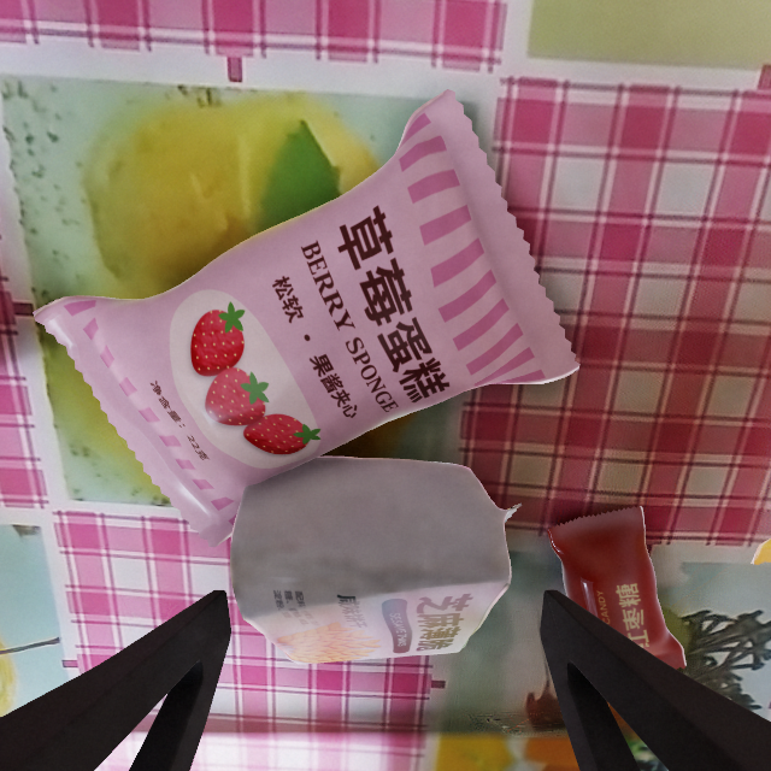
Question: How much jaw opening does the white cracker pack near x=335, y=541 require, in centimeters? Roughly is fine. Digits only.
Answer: 5

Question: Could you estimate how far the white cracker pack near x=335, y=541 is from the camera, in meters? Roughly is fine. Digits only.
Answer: 0.08

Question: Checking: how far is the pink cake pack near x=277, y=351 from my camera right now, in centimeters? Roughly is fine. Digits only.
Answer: 7

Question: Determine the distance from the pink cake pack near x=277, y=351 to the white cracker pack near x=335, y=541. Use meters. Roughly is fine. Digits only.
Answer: 0.04

